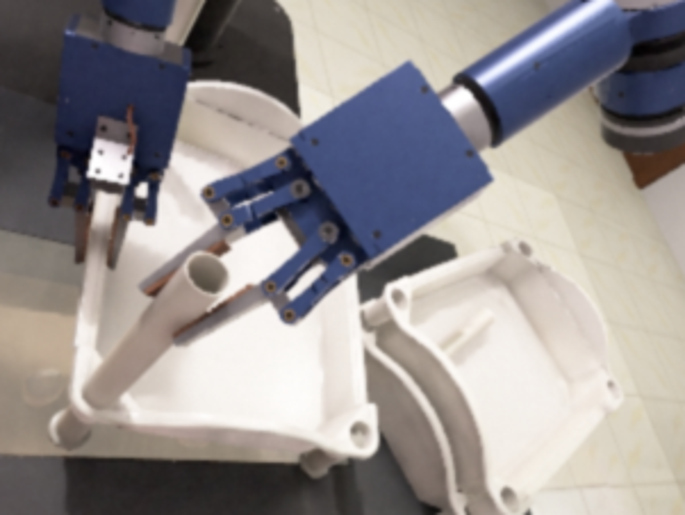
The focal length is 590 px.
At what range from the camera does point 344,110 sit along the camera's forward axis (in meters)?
0.327

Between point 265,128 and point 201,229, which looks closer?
point 201,229

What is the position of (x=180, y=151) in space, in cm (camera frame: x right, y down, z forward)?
(-18.7, -12.1, 68.1)

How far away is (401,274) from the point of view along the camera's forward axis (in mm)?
881

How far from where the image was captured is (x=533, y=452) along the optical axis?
75.9 cm

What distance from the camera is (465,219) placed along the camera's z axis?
77.89 inches

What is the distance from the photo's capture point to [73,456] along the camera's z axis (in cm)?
47.2

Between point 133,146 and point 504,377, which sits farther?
point 504,377

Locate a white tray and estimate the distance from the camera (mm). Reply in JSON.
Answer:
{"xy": [524, 399], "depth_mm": 818}

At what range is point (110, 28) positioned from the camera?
387 millimetres

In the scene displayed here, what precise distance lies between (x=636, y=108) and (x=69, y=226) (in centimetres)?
50.2

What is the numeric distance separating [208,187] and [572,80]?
20.9cm

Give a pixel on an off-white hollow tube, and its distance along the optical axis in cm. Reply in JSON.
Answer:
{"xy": [105, 383], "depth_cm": 38.2}

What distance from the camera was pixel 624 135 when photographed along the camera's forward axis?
0.404 metres

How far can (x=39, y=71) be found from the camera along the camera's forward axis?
70.8 cm

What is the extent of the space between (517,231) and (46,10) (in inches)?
69.08

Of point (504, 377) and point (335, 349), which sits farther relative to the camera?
point (504, 377)

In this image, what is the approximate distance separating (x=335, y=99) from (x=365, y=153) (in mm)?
1592

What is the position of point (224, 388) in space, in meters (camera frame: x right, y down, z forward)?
(-0.114, 0.127, 0.551)
